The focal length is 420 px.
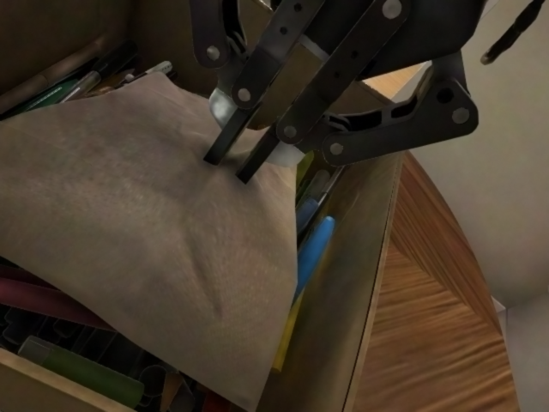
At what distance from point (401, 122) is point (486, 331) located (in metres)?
0.300

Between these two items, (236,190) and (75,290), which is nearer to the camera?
(75,290)

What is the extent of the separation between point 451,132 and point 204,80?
8.04 inches

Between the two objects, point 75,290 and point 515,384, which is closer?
point 75,290

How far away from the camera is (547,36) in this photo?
1.353 metres

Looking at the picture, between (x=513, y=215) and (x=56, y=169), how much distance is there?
6.251 ft

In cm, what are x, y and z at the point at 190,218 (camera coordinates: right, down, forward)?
(-3.3, 0.5, 16.5)

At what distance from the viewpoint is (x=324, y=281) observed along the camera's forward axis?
24.0 centimetres

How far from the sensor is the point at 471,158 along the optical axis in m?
1.674

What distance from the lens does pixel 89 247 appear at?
0.500ft

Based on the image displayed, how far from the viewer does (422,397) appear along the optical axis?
1.000ft

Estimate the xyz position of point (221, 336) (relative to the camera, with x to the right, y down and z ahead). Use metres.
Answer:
(-0.020, 0.051, 0.164)

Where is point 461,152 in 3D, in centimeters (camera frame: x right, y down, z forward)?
(74.2, -21.2, 167.5)

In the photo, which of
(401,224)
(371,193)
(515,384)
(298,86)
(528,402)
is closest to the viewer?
(371,193)

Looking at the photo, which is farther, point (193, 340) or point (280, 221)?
point (280, 221)

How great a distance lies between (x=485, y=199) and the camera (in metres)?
1.748

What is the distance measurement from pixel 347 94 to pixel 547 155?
159.8 centimetres

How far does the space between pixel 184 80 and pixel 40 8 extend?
0.405 feet

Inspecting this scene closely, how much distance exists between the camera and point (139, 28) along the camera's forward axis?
29.7 centimetres

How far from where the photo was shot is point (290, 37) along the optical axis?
0.148 meters

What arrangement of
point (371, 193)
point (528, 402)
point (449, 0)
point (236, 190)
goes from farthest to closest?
point (528, 402), point (371, 193), point (236, 190), point (449, 0)

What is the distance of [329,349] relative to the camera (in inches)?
7.42

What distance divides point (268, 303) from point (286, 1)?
0.373 ft
